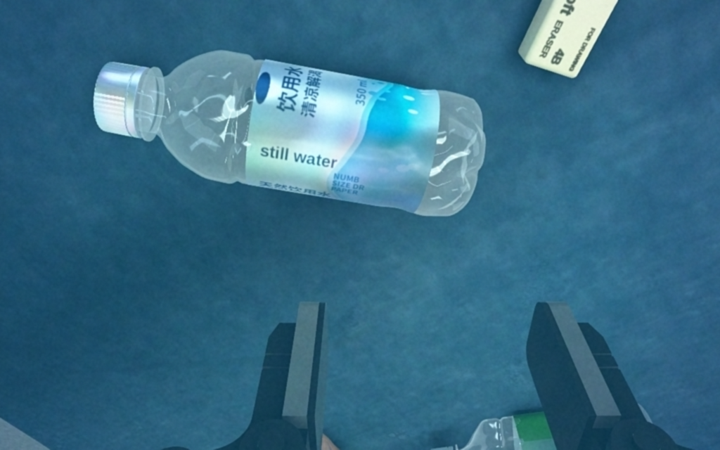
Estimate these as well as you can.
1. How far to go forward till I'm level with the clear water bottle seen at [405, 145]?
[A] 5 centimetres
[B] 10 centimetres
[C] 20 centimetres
B
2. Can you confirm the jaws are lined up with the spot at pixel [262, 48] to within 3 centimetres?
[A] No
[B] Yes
A
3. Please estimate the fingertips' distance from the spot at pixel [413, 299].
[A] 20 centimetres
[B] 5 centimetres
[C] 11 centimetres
A
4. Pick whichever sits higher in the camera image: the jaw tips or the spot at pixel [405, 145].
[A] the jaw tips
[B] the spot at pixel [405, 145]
B
